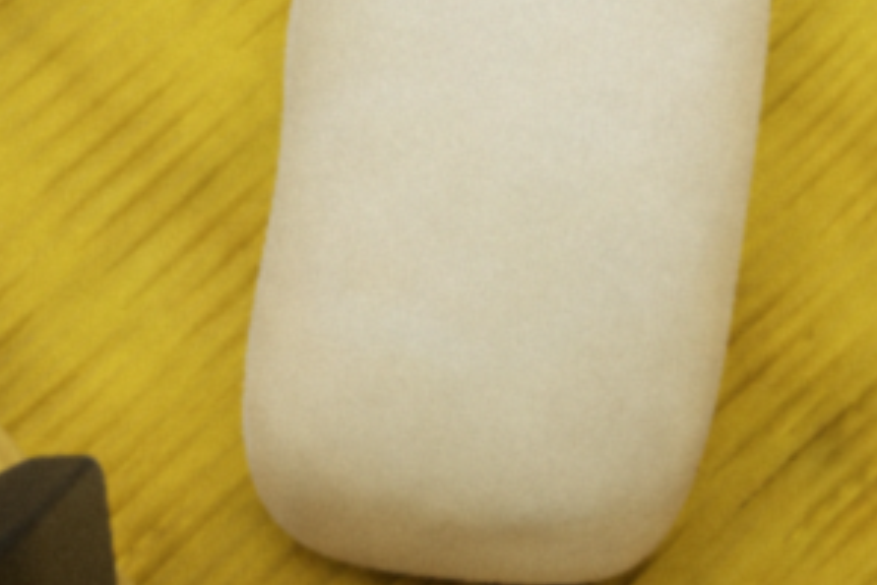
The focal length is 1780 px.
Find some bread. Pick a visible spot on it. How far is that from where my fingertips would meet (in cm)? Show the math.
Where the fingertips would meet: at (724, 520), depth ≈ 10.9 cm
Bread: at (456, 66), depth ≈ 21.0 cm
Ahead = object depth − fingertip depth = 21.0 − 10.9 = 10.1 cm
Right of the fingertips ≈ -2.0 cm
Down from the fingertips ≈ -3.1 cm
Total distance = √(ahead² + right² + down²) = √(10.1² + (-2.0)² + (-3.1)²) = 10.8 cm
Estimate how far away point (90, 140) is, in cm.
26.0
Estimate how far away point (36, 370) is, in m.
0.244
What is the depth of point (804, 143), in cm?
24.6
